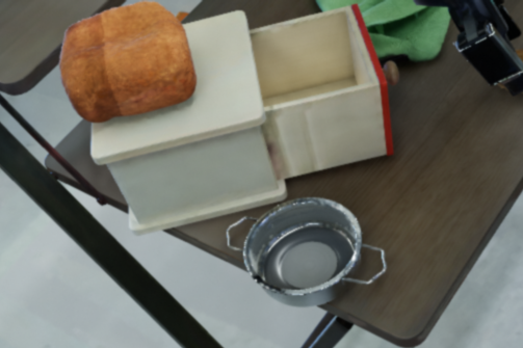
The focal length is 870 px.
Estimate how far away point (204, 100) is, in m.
0.740
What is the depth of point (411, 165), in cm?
78.3
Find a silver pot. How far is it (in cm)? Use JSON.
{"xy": [304, 233], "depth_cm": 76.2}
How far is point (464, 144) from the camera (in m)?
0.783
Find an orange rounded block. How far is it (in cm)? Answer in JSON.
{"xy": [115, 77], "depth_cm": 69.9}
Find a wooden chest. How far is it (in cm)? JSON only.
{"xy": [334, 88], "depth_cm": 85.7}
